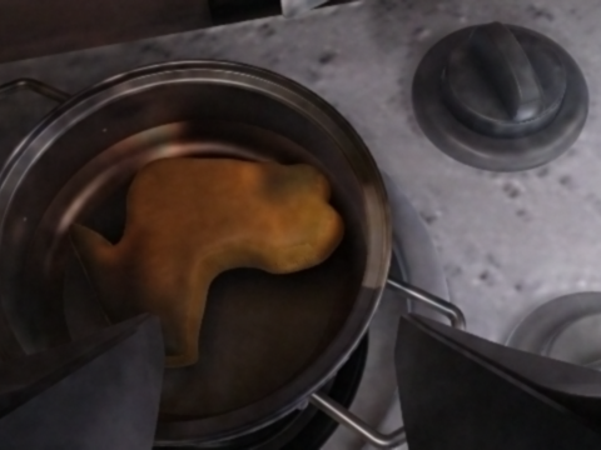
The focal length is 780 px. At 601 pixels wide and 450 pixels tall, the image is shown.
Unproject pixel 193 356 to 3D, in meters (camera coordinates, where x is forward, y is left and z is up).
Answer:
(0.182, 0.025, -0.031)

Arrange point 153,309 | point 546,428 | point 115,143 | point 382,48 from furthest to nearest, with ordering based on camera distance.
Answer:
point 382,48 → point 115,143 → point 153,309 → point 546,428

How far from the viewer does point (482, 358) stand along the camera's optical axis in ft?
0.29

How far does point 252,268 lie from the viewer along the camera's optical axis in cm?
20.5

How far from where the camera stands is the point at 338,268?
205mm

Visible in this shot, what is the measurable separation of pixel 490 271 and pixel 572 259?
0.078 feet

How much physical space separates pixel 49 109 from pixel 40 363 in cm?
18.7

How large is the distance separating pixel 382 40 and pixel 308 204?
3.72 inches

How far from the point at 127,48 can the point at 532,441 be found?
22.3cm

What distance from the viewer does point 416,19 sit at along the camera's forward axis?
265mm

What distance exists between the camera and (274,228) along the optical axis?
0.618 ft

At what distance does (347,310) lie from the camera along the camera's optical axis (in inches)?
7.83

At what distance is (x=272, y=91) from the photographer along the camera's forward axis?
19.7 cm

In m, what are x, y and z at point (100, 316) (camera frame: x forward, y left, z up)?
(0.201, 0.052, -0.024)

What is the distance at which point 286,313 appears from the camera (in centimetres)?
20.0

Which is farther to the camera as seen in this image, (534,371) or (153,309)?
(153,309)

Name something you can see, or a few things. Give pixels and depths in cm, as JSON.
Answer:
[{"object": "stove knob", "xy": [497, 70], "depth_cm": 23.3}, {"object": "toy food", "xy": [168, 258], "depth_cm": 18.9}]

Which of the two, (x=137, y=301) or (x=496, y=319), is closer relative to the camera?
(x=137, y=301)
